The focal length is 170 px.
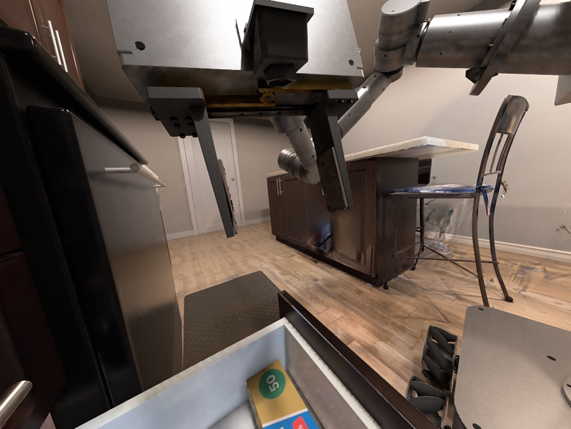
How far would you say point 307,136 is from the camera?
12.75 inches

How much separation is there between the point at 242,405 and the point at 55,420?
0.24m

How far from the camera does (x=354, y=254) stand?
4.179 ft

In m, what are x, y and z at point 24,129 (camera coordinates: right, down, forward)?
(-0.270, -0.088, 0.179)

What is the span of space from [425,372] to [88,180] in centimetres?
101.8

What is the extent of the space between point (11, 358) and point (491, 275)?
2.08 m

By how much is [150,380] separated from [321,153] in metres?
0.45

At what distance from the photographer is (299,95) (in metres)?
0.13

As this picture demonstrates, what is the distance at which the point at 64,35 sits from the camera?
1066mm

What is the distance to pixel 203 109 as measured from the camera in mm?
100

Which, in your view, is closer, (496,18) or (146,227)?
(496,18)

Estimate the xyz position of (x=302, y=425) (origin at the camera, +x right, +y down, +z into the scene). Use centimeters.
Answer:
(2.3, 28.6, 23.5)

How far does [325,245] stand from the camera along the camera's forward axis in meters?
1.53

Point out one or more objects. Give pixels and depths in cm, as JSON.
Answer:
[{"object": "blue sandwich bag box", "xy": [270, 408], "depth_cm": 25.6}, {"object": "chair", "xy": [511, 112], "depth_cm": 70.8}]

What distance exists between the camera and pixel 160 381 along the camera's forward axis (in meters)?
0.36

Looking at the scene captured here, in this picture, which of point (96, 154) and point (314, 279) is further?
point (314, 279)

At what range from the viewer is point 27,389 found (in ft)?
0.43

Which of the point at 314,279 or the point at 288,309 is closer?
the point at 288,309
